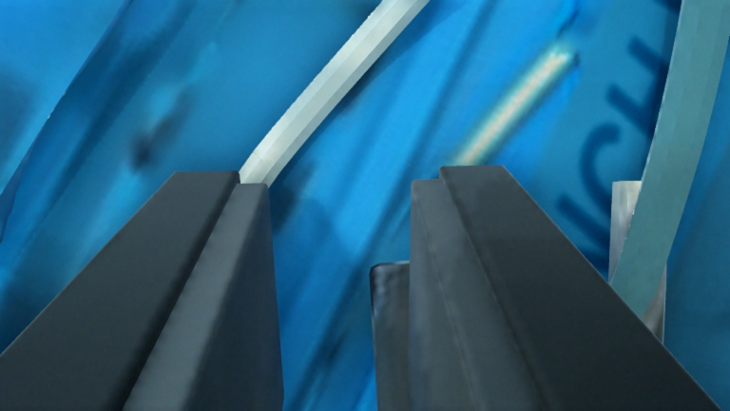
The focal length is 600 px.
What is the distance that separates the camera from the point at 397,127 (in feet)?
0.243

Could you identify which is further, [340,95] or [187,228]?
[340,95]

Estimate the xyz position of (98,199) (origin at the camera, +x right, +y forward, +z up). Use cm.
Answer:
(-3.2, 7.3, 0.1)

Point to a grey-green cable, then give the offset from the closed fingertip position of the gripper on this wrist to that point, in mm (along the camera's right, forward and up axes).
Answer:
[690,77], offset (37, -2, 23)

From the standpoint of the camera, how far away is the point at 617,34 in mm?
75

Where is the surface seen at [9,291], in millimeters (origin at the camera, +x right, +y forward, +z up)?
(-42, 72, -10)

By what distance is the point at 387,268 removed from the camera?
0.071 meters

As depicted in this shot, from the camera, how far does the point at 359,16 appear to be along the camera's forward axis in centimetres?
7.5

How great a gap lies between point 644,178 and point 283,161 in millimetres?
41

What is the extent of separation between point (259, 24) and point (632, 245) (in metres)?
0.051

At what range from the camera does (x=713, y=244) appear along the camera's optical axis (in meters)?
0.074

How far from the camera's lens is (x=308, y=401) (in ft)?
0.236

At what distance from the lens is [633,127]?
75mm

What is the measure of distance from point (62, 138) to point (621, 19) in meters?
0.070

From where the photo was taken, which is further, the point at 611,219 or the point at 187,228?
the point at 611,219

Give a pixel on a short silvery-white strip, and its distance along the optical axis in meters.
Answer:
(625, 197), 0.070 meters

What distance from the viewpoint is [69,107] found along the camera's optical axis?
7.3 centimetres
